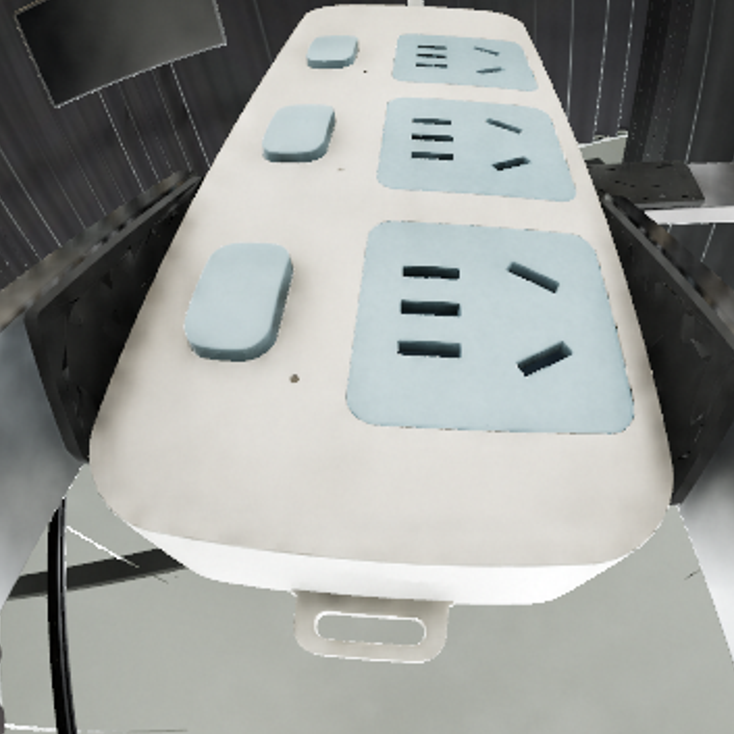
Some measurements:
**Question:** Quick one: the white power strip seen at <485, 344> or point <683, 169>, which is farther out from the camera?
**Answer:** point <683, 169>

**Question:** Depth difference? point <335, 132> vs. point <98, 437>. [centimeters] Just the number.
**Answer:** 3.4

**Question:** For this image, is point <352, 202> less than 20 centimeters away from the camera?
**Answer:** yes

